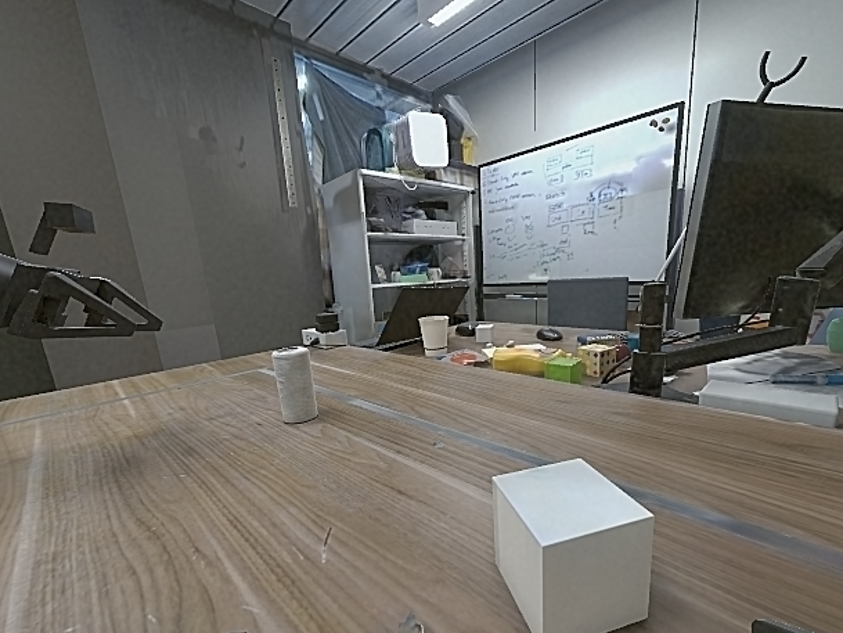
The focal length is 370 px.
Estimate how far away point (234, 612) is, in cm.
22.7
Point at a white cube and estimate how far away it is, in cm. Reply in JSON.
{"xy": [555, 556], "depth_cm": 18.0}
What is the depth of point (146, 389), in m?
0.745
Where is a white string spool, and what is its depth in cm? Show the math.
Location: (292, 380)
Edge pixels: (289, 347), (300, 423)
Apparent size = sqrt((300 - 289)^2 + (423 - 347)^2) = 77 px
Physical size: about 10.7 cm
Distance from the camera = focal length * physical size / apparent size = 370 * 10.7 / 77 = 51.4 cm
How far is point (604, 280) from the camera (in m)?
1.804
